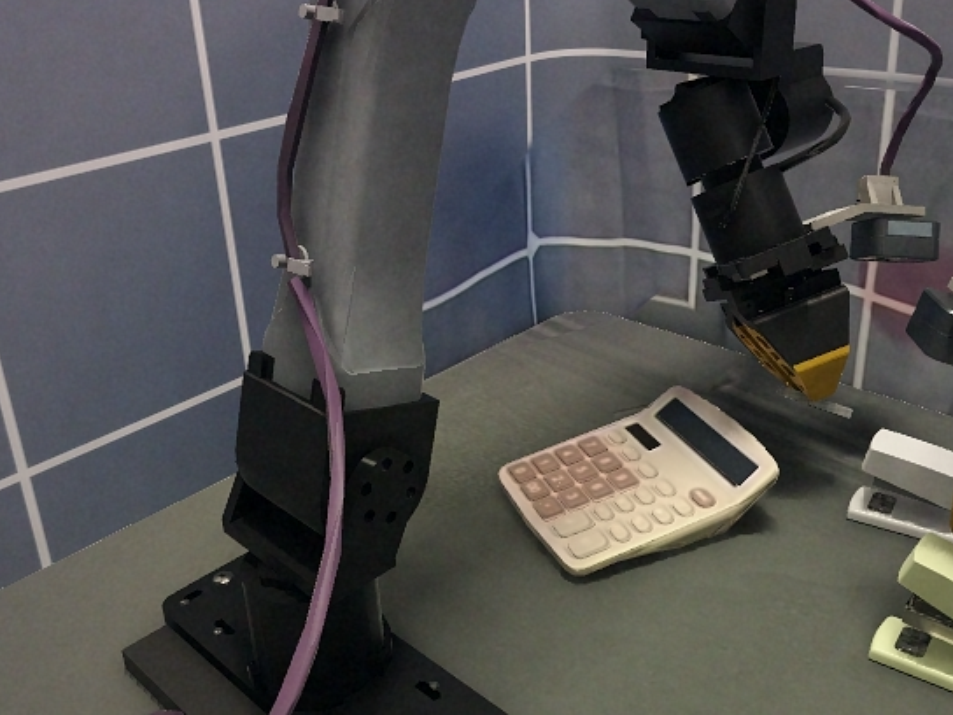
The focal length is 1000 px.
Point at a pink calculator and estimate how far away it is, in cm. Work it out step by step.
Pixel: (671, 498)
Endpoints: (536, 534), (751, 435)
Apparent span = sqrt((751 - 536)^2 + (534 - 435)^2) = 237 px
Actual span: about 14.7 cm
Distance = focal length * actual span / apparent span = 1000 * 14.7 / 237 = 62.0 cm
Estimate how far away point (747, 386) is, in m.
0.768
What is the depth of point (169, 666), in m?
0.502
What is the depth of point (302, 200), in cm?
42.8
